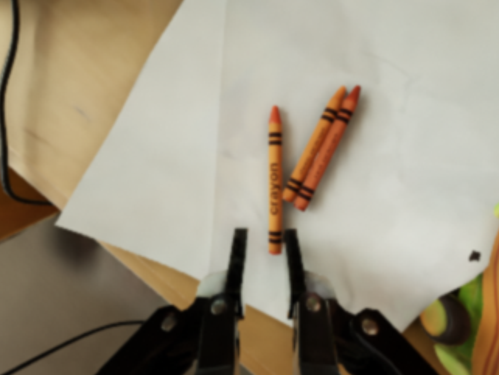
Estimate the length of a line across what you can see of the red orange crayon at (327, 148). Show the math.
Real size: about 8.0 cm
Edge pixels: (298, 209), (359, 85)
Apparent size = sqrt((359 - 298)^2 + (209 - 85)^2) = 138 px
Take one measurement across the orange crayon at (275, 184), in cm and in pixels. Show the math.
Real size: about 8.8 cm
Edge pixels: (275, 105), (275, 254)
Apparent size = 254 - 105 = 149 px
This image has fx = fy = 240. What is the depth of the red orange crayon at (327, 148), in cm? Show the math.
Distance from the camera = focal length * real size / apparent size = 240 * 8.0 / 138 = 13.9 cm
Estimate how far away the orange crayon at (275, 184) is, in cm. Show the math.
Distance from the camera = focal length * real size / apparent size = 240 * 8.8 / 149 = 14.2 cm
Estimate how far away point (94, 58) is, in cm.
15.4
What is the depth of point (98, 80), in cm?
15.5
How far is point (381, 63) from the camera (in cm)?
14.4
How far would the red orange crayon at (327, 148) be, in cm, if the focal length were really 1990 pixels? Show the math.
Distance from the camera = focal length * real size / apparent size = 1990 * 8.0 / 138 = 115.4 cm
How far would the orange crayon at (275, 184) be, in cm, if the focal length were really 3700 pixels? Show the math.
Distance from the camera = focal length * real size / apparent size = 3700 * 8.8 / 149 = 218.5 cm
